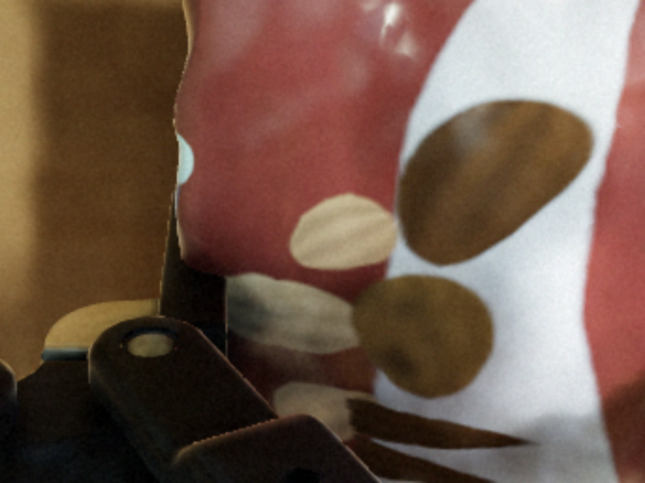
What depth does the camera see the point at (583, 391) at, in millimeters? 150 millimeters
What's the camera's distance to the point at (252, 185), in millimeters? 133 millimeters
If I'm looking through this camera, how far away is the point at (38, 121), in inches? 7.5 inches
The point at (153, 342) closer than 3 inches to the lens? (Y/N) N
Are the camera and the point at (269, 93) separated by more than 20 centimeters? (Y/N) N
